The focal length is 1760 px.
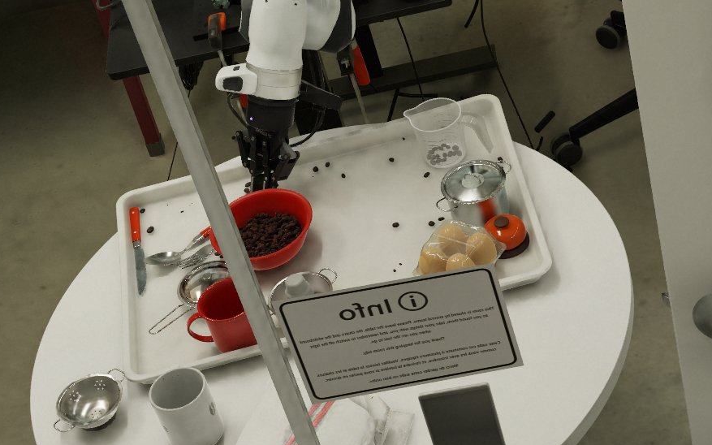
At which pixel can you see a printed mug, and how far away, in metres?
(187,412), 2.403 metres

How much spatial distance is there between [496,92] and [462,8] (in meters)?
0.369

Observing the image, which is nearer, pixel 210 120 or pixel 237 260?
pixel 237 260

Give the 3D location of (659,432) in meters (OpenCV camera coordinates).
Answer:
(0.561, 0.387, 3.229)

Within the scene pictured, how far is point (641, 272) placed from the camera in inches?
139.58

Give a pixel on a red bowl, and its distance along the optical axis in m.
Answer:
(271, 206), 2.770 m

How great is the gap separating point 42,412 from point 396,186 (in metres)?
0.655

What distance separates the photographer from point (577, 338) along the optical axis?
2454mm

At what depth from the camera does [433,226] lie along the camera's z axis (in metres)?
2.693

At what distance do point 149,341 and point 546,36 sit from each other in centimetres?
184.0

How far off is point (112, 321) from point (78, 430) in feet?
0.725

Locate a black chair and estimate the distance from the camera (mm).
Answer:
[607, 114], 3783 mm

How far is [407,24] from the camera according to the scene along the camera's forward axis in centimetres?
437.4

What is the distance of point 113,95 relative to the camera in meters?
4.448

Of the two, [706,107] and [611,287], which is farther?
[611,287]

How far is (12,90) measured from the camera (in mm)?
4571

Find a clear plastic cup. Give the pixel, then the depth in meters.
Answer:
[436, 130], 2.725 meters

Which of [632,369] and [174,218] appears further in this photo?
[632,369]

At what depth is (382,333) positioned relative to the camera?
1.690 m

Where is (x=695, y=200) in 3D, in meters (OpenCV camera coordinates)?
(0.377, -0.024, 1.946)

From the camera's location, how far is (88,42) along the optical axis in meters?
4.655
